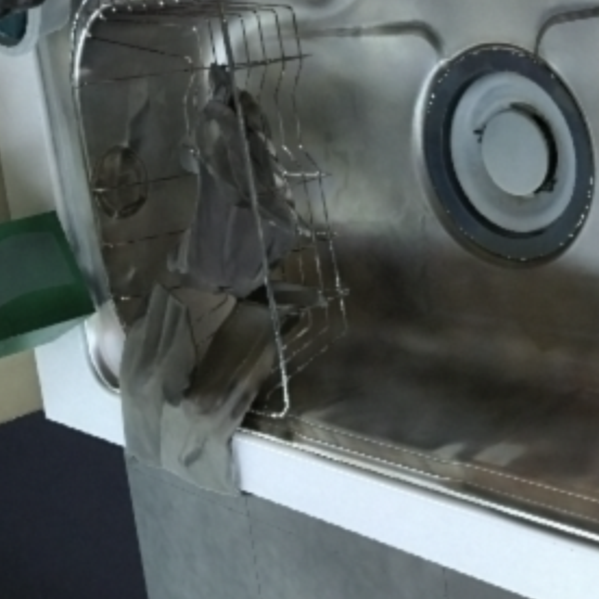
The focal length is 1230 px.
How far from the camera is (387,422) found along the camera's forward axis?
1020 mm

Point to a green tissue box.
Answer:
(31, 265)

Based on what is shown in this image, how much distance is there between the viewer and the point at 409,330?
118.6 centimetres

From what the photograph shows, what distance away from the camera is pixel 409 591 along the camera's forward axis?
7.855 ft

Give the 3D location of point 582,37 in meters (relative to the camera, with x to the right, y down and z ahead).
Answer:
(0.223, -0.206, 0.959)

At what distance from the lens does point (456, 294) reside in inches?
44.77

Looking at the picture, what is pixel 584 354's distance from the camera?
1.032 m

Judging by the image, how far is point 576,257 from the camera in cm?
102.8

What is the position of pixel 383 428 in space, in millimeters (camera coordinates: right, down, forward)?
(67, 103, 1007)

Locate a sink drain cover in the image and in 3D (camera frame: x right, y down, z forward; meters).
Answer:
(491, 133), at (0.171, -0.148, 1.087)

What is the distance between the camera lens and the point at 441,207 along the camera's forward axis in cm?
114.0

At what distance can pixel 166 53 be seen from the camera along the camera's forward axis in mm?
1213
